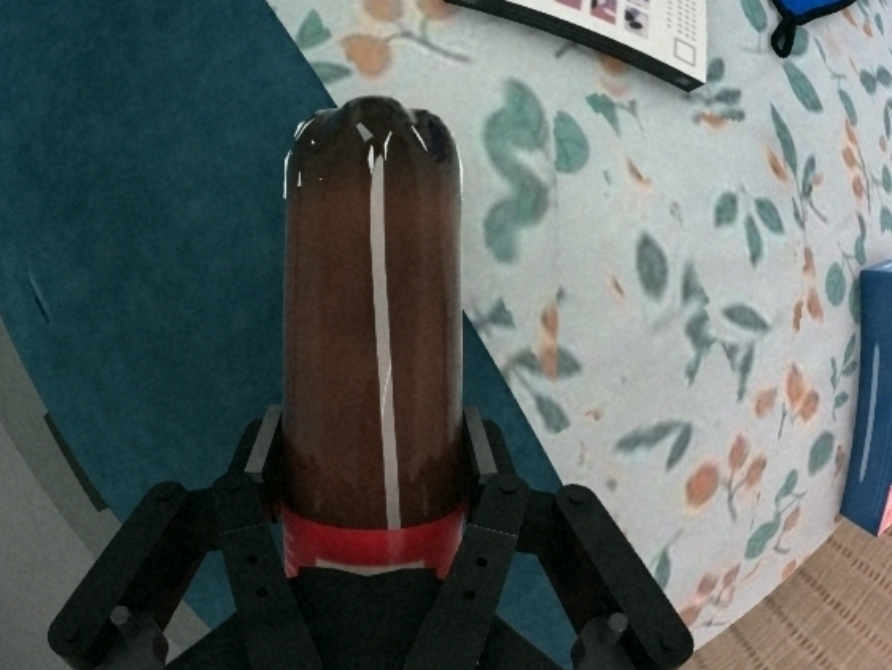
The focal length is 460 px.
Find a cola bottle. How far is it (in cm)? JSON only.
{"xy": [383, 287], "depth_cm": 11.9}
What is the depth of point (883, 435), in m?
0.185
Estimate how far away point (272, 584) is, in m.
0.080
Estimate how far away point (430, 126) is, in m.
0.133
